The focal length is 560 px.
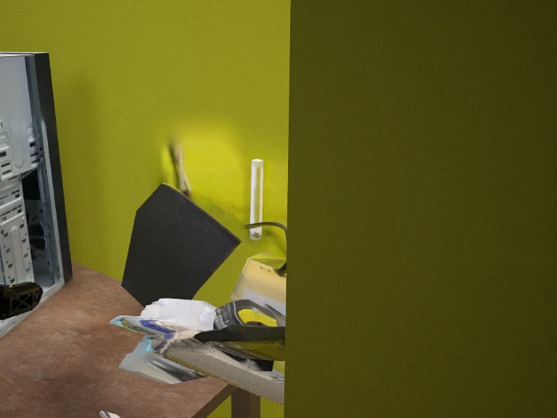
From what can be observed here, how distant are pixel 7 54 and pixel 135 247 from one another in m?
0.38

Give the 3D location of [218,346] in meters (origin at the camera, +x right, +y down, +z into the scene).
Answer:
(-0.070, 0.160, 0.647)

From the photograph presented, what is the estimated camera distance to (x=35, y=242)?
994mm

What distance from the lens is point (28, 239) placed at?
0.96 metres

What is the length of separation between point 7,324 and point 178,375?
0.37m

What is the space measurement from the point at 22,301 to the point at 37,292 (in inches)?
1.37

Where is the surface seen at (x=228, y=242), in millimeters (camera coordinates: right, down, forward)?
(-69, 47, 777)

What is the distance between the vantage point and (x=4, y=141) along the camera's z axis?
33.79 inches

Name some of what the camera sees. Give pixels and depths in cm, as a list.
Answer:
- dark flat panel (183, 242): 82.6 cm

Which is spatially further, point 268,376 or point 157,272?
point 157,272

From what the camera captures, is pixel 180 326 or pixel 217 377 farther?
pixel 180 326

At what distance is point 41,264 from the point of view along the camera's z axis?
1005mm

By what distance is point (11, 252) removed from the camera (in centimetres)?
91.8

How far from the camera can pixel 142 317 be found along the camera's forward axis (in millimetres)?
724

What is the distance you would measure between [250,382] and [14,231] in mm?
510

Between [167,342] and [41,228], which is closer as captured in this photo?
[167,342]

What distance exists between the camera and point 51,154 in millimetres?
957

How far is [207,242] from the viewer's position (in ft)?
2.62
